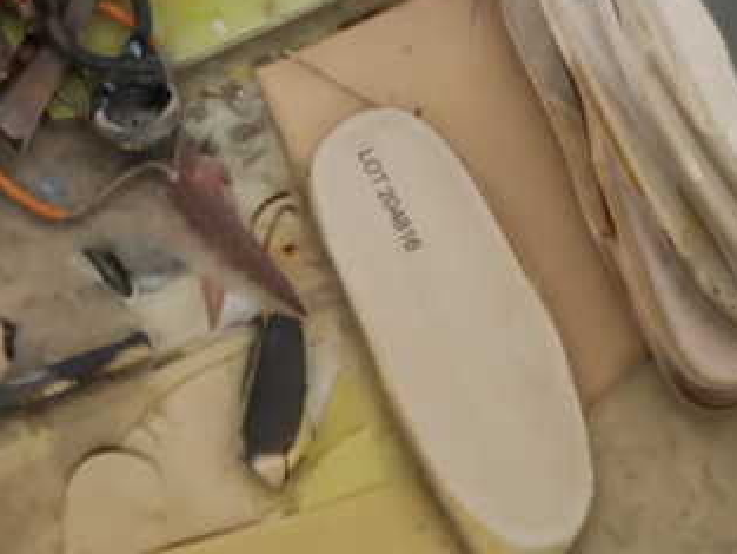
Could you estimate how far the beige sole at pixel [507, 364] is from the camera? Give it in centimeters. Reply in plain English.
Somewhere near 81.0 centimetres.
The point at [538, 147] — depth? Give it in centimeters. Reply in plain English.
Estimated at 84.8 centimetres.
Roughly how far is the beige sole at pixel [507, 364] from the point at [528, 130] in the actual scene? Give it in centimeters. Reply in plain English.
roughly 12.9 centimetres
How far does the camera sit from the point at [613, 458]? Give it in centimeters. Reply in plain English.
Around 82.9 centimetres.
Guess how far the point at [472, 524] is from the lens. Give it in centimeters. Reply in plain English.
Maybe 79.4 centimetres.
How much distance separates the camera from the point at [472, 189]? Give it in centimeters. Reply in plain English.
That's 81.6 centimetres.
